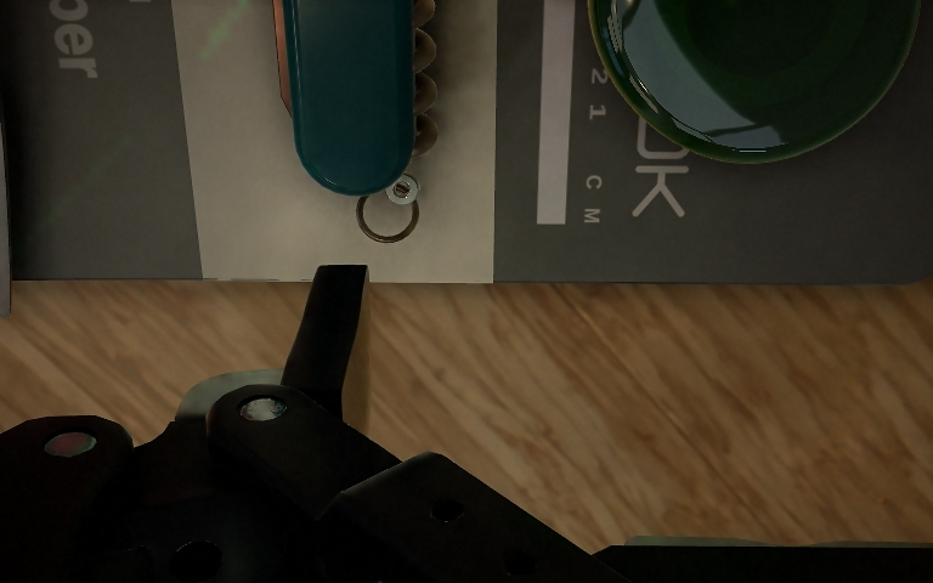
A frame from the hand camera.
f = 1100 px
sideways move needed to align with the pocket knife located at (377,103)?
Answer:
42mm to the left, approximately.
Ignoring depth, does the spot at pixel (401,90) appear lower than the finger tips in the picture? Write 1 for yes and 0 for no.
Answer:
0.
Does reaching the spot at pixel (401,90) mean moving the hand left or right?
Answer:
It's left for the spot at pixel (401,90).
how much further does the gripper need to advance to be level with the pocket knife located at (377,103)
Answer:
Looks like 16mm.
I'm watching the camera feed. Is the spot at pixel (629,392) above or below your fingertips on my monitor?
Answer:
In the image, the spot at pixel (629,392) is below the fingertips.
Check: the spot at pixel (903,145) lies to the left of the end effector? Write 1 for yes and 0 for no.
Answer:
0
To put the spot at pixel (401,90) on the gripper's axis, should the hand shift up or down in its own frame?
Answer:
Move up.
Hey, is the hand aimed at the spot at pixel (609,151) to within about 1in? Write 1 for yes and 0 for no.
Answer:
1
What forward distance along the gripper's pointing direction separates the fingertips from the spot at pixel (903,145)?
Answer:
30mm more.
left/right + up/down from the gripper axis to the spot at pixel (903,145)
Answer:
The gripper should go 49mm to the right and 14mm up.
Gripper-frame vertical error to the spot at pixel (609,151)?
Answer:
The up/down offset of the spot at pixel (609,151) from the tool axis, in the end effector's frame, is 13mm up.
